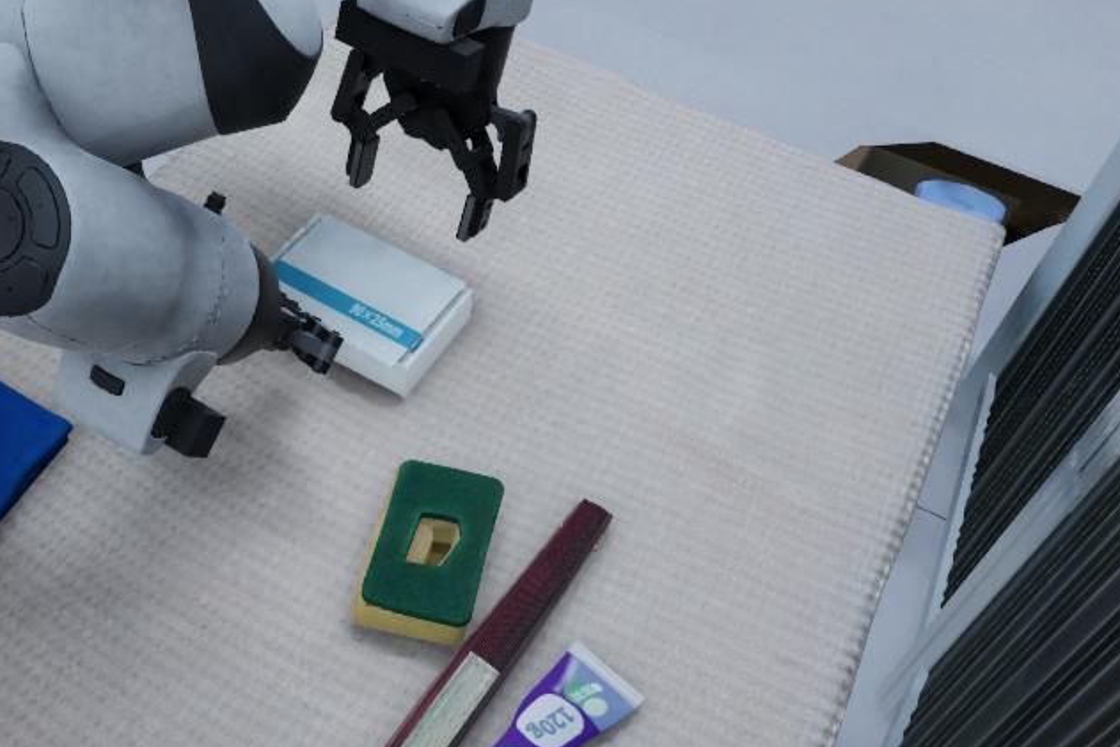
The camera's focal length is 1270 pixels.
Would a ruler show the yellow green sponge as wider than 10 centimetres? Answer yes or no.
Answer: No.
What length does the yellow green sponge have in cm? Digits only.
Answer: 11.0
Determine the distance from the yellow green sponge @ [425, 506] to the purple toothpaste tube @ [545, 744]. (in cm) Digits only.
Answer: 16.1
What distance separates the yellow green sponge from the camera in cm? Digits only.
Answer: 78.4
